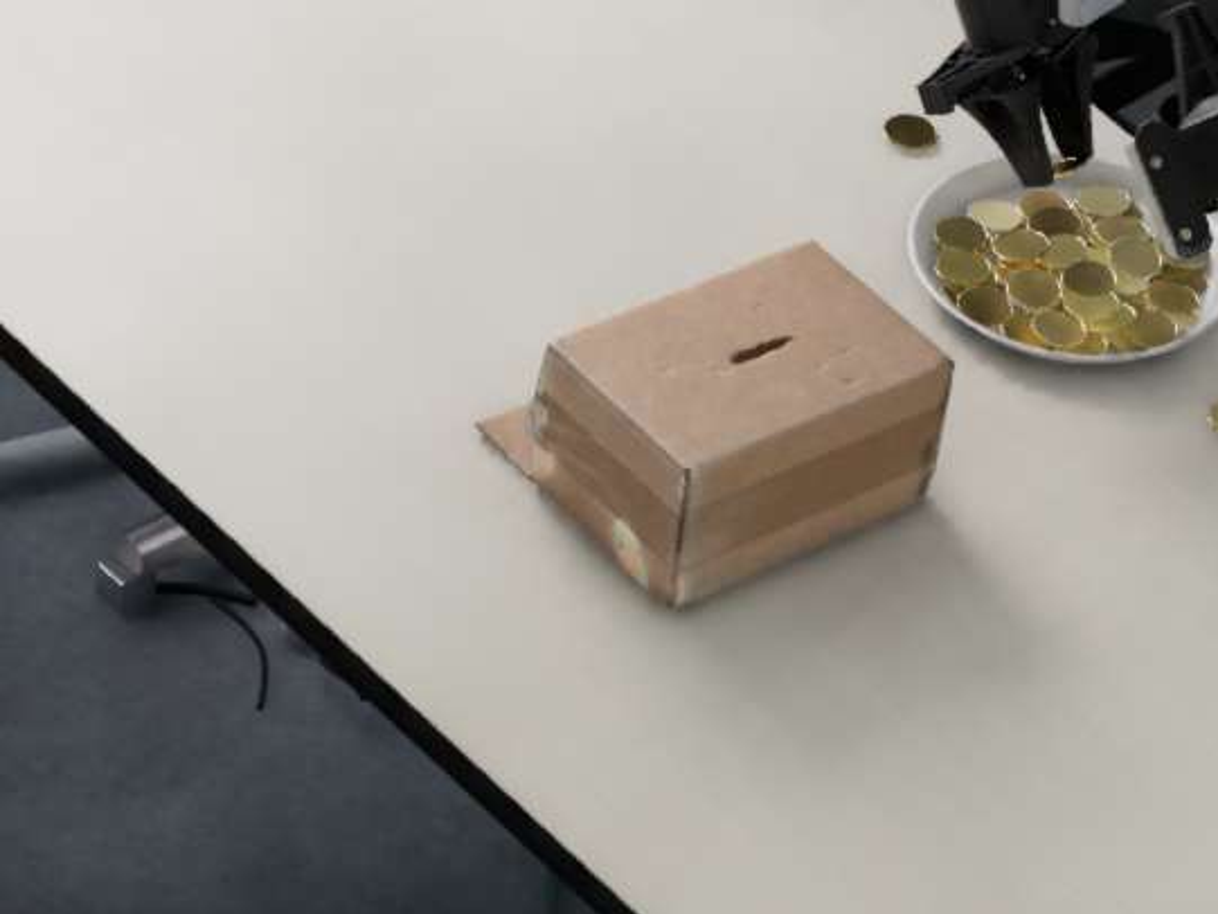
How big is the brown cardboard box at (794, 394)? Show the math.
Actual size ≈ 23.3 cm
Opposite edges: (554, 501), (925, 337)
Size in pixels = sqrt((925 - 554)^2 + (501 - 337)^2) = 406 px
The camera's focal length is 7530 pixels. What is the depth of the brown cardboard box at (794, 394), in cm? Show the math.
Distance from the camera = focal length * actual size / size in pixels = 7530 * 23.3 / 406 = 432.1 cm
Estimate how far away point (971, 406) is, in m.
4.45
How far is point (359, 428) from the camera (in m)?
4.36
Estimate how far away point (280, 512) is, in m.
4.29
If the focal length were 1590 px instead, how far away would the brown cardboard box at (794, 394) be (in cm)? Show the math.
Distance from the camera = focal length * actual size / size in pixels = 1590 * 23.3 / 406 = 91.2 cm
